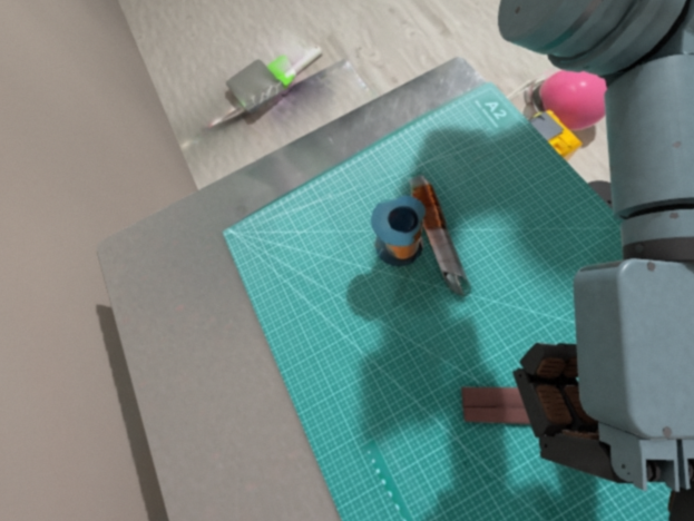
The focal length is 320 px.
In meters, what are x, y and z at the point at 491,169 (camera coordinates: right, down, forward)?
(0.194, -0.122, 0.434)

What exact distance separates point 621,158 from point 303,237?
1.072 ft

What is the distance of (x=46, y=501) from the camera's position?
0.327m

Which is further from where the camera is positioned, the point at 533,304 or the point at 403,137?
the point at 403,137

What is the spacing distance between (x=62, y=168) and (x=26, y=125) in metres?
0.086

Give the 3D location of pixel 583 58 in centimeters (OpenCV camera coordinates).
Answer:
(14.9, -12.8, 20.4)

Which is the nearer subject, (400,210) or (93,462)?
(400,210)

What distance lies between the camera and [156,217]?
0.472m

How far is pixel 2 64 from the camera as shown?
2.038 feet

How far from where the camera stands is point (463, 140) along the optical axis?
45.3cm

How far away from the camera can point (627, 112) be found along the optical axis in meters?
0.200

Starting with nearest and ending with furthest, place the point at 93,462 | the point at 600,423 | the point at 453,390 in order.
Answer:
the point at 600,423 → the point at 453,390 → the point at 93,462

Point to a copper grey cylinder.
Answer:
[448, 268]

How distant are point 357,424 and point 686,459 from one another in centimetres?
26.2

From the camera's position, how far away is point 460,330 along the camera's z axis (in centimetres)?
37.3

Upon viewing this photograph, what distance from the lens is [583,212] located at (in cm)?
40.2

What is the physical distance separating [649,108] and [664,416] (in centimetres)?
17.1

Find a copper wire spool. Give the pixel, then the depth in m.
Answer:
(401, 213), 0.361 m

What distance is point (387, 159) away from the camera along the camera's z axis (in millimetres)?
457
